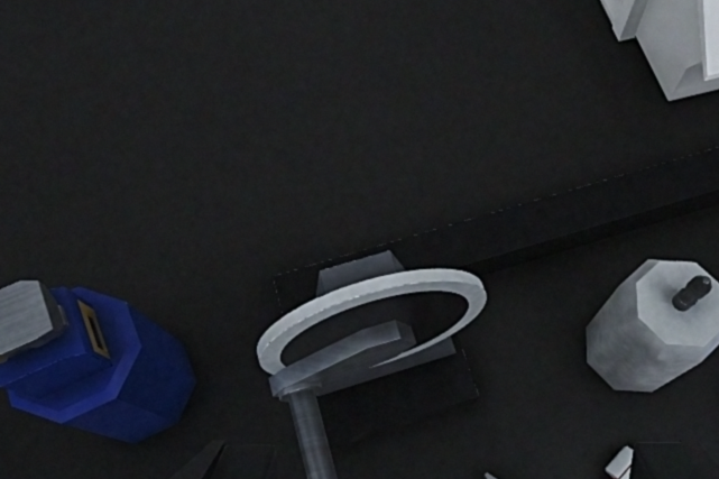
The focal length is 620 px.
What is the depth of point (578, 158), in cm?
36.4
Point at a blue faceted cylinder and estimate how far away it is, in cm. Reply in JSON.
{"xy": [130, 357], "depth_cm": 25.3}
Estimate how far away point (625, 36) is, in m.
0.391
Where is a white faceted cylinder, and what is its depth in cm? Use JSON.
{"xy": [638, 314], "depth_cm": 25.6}
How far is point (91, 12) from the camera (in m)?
0.401
